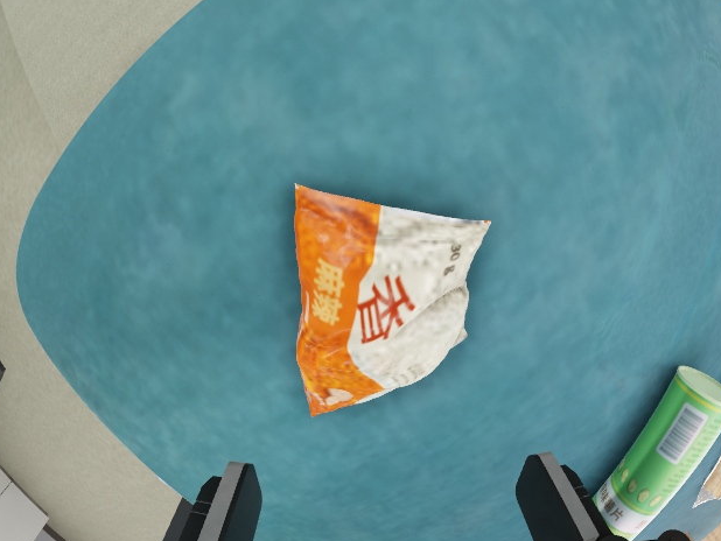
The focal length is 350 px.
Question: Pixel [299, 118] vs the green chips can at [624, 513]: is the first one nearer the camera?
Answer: Yep

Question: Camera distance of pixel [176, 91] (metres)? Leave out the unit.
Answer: 0.155

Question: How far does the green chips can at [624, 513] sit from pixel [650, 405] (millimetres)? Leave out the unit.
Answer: 101

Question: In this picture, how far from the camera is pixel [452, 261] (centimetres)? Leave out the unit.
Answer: 14.9

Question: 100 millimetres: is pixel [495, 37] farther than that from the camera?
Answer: Yep

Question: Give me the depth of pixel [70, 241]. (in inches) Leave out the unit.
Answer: 7.0

